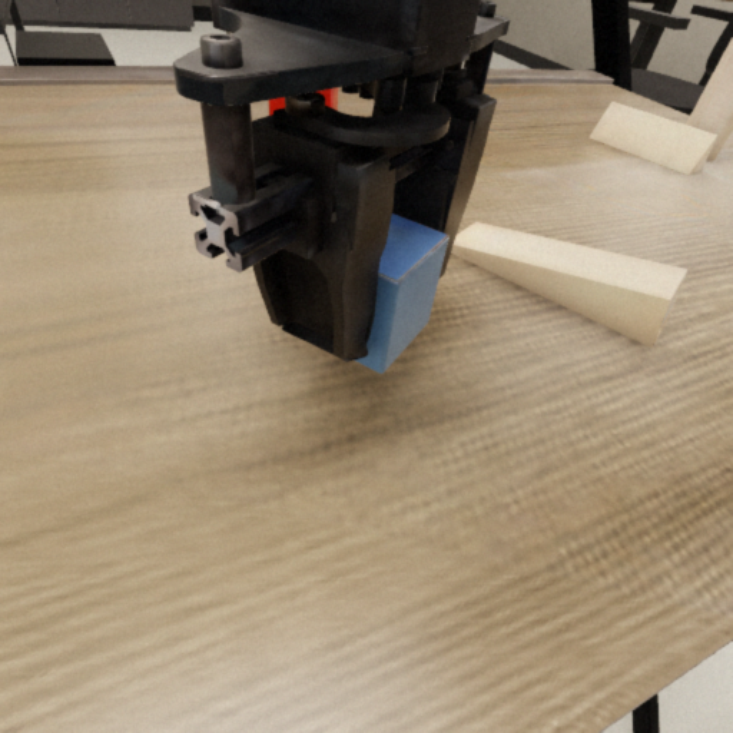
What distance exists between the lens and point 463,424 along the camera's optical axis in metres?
0.140

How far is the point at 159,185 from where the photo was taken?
0.227m

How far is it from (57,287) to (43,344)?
30 mm

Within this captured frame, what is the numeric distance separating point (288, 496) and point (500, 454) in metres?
0.059

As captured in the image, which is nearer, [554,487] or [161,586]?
[161,586]

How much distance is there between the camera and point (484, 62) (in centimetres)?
12.5

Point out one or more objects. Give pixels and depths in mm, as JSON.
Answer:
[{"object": "wooden triangular prism", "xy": [656, 141], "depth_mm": 327}, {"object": "wooden block", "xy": [639, 307], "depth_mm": 171}]

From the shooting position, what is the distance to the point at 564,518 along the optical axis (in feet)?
0.398

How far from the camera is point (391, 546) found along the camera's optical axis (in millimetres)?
111

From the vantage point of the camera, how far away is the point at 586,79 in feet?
1.586

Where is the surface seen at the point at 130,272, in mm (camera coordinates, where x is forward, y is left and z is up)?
(176, 86, 34)

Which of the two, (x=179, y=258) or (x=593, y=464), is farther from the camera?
(x=179, y=258)

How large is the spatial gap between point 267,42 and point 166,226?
145mm

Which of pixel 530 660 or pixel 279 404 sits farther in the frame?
pixel 279 404

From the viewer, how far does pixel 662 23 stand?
1.352 m

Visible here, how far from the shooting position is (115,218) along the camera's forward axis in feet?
0.662

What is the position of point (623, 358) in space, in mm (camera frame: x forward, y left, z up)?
(171, -92, 3)

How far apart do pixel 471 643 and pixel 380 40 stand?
114 millimetres
